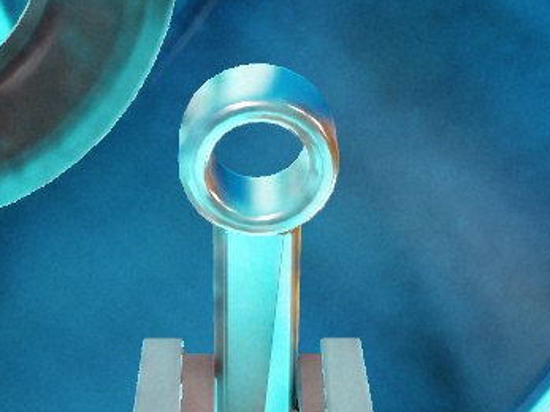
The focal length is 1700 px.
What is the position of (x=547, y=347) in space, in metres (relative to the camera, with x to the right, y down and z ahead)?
(0.043, 0.023, 0.270)

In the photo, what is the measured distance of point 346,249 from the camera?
0.278m

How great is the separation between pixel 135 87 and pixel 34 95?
1.2 cm

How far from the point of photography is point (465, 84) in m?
0.278

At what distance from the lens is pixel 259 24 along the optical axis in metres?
0.289

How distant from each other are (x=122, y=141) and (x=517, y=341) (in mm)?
74

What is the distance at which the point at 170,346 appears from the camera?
15.1 cm

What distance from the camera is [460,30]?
27.9 centimetres

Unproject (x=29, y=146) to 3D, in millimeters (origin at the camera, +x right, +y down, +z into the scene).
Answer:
(-28, -7, 190)

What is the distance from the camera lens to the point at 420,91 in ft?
0.920

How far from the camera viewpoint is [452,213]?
0.277 metres

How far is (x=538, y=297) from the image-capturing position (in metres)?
0.272

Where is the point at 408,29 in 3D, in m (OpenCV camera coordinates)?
(0.022, -0.029, 0.282)

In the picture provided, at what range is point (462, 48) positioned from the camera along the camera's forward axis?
0.914 feet

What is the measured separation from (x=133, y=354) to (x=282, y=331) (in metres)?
0.129

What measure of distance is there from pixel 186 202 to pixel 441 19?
0.169ft
